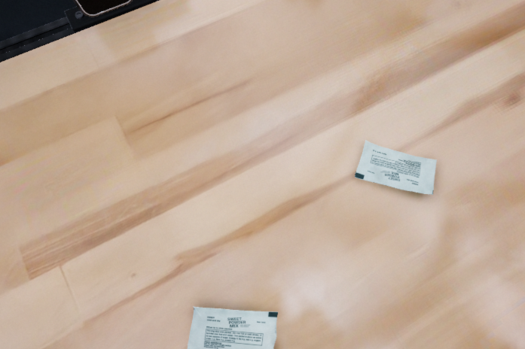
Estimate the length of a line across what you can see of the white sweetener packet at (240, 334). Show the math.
True span ≈ 6.0 cm
Endpoints: (189, 331), (276, 337)
Apparent span = √((276 − 189)² + (337 − 331)²) = 87 px
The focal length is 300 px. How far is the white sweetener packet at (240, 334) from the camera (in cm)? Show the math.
Depth = focal length × true span / apparent span = 300 × 6.0 / 87 = 20.7 cm
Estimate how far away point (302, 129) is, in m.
0.25
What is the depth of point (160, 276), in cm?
21.7
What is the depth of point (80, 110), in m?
0.24
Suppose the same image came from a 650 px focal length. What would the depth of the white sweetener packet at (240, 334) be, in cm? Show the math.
Depth = focal length × true span / apparent span = 650 × 6.0 / 87 = 44.8 cm
